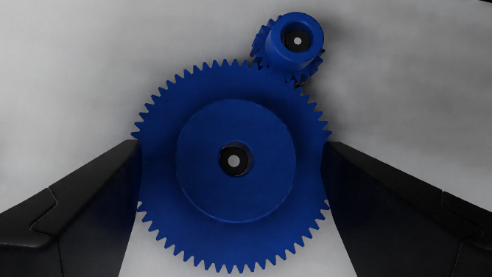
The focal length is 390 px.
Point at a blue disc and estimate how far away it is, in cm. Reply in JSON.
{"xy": [202, 200], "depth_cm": 10.3}
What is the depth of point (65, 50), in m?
0.132
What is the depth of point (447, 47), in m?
0.135
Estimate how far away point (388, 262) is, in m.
0.077
